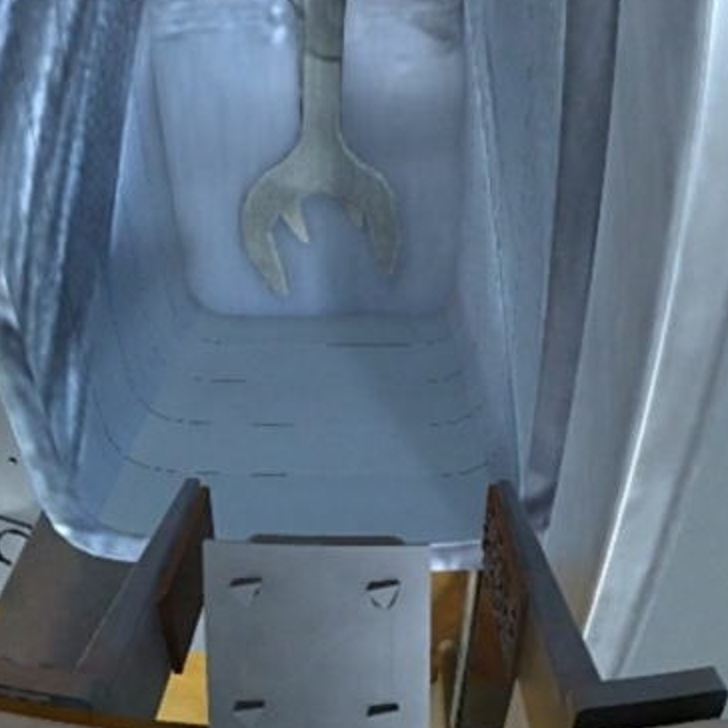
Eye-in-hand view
* **deeper object, the spot at (191,287) vs the spot at (89,471):** The spot at (191,287)
* **deeper object, the large open-ended wrench near (265,201) vs the spot at (327,515):** The large open-ended wrench near (265,201)
* **deeper object, the spot at (297,299) vs the spot at (31,321):** The spot at (297,299)
* **deeper object, the spot at (227,159) vs the spot at (529,701):** The spot at (227,159)
